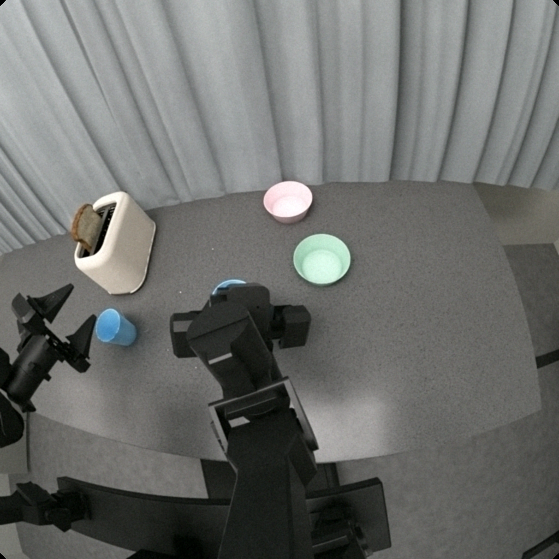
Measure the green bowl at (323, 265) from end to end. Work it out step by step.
Physical size ≈ 11.1 cm
Edge pixels: (303, 277), (340, 240)
Apparent size = √((340 - 303)² + (277 - 240)²) = 52 px
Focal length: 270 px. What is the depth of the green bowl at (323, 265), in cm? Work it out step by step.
Distance from the camera = focal length × physical size / apparent size = 270 × 11.1 / 52 = 57.6 cm
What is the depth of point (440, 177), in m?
0.640
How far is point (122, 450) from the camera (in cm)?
114.5
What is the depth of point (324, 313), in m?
0.535
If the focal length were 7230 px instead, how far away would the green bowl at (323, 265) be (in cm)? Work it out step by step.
Distance from the camera = focal length × physical size / apparent size = 7230 × 11.1 / 52 = 1543.3 cm
